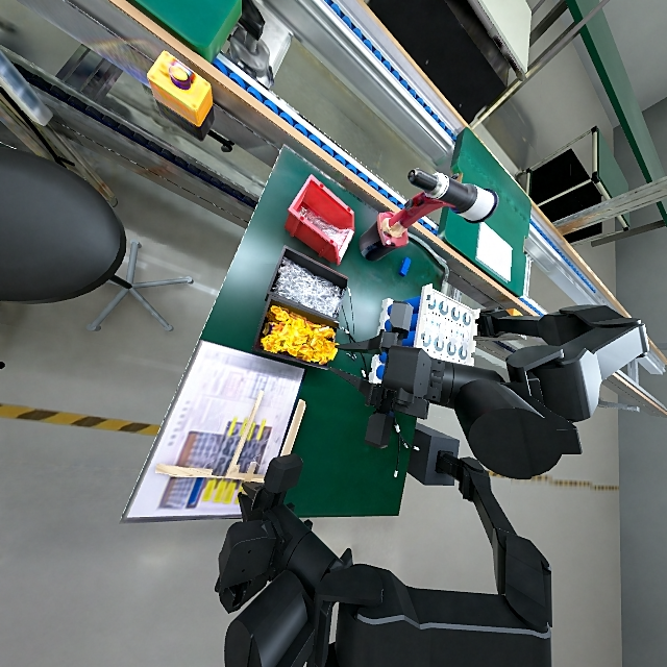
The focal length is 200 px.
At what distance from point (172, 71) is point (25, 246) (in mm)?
472

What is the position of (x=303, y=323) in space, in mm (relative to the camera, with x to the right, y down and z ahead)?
(-62, -21, 411)

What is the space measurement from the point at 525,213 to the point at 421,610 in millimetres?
1308

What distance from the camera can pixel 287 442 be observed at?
40.8 centimetres

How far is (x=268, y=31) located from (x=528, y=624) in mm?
1294

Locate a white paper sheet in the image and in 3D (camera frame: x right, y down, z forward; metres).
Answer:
[492,249], at (0.595, -0.314, 0.740)

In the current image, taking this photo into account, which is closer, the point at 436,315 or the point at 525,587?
the point at 525,587

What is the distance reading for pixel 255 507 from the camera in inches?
12.15

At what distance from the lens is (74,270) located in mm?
454

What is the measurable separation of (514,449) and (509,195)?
1122mm

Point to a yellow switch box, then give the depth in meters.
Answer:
[175, 91], 0.358 meters

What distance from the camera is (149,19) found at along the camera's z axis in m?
0.351

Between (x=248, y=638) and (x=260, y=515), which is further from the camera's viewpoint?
(x=260, y=515)

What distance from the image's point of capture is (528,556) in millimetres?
273

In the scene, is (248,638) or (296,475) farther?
(296,475)

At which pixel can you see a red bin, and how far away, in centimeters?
[322, 200], 45.4 centimeters

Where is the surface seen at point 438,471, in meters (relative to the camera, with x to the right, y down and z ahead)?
(0.319, 0.421, 0.602)

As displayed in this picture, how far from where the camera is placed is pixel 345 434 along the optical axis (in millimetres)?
489

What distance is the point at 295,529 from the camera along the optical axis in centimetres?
27.8

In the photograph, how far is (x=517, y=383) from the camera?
0.188 metres

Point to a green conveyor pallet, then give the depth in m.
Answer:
(479, 170), 0.746 m
